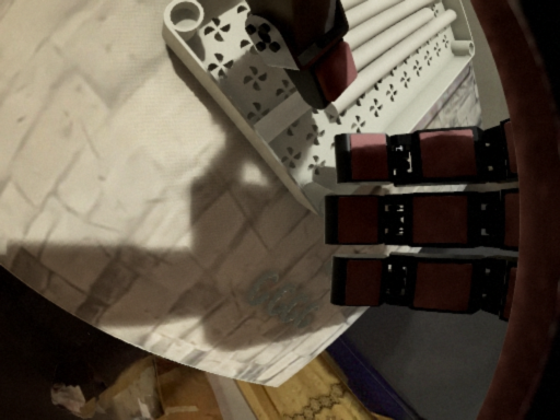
Relative to the point at (323,106), how far back does the point at (305,178) sit? Roughly is fine.
approximately 7 centimeters
Hey, which is nearer the camera, the white tube @ (387,39) or the point at (462,53)?
the white tube @ (387,39)
how far is it the point at (377,143) to the white tube @ (387,39)
Roughly is fine.
approximately 10 centimeters
Estimate the camera's range to the point at (377,143). Roughly is fine.
approximately 12 centimeters
Please compare the point at (328,224) and the point at (333,156) and say which is nearer to the camera.
the point at (328,224)
